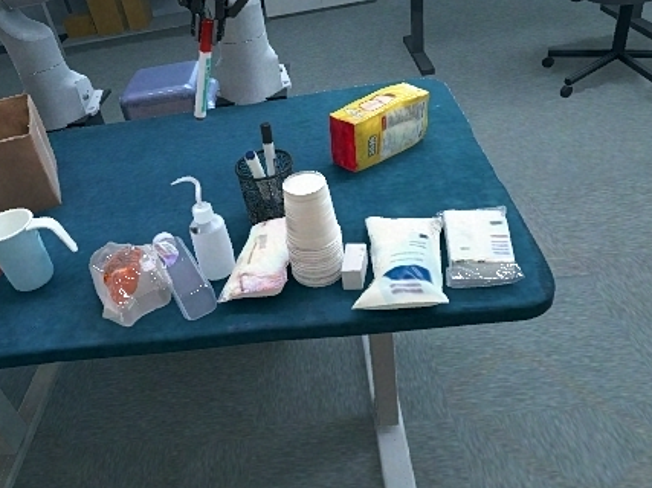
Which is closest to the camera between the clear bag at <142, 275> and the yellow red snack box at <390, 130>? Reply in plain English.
Looking at the clear bag at <142, 275> and the yellow red snack box at <390, 130>, the camera sits closer to the clear bag.
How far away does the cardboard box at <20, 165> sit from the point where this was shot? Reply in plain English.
Relative to the camera, the cardboard box at <20, 165> sits at a depth of 0.902 meters.
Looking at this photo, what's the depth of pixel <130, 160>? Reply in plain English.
The distance from the camera to pixel <130, 160> is 1.081 meters.
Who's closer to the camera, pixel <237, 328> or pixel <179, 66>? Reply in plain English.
Pixel <237, 328> and pixel <179, 66> differ in depth, and the closer of them is pixel <237, 328>.
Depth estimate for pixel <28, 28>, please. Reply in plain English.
The distance from the camera to pixel <28, 28> comes out to 1.135 meters.
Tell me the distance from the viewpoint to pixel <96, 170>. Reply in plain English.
Seen from the camera, pixel <96, 170> lies at a depth of 1.068 meters.
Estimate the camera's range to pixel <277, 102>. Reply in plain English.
Relative to the camera, pixel <277, 102> sits at a depth of 1.213 meters.
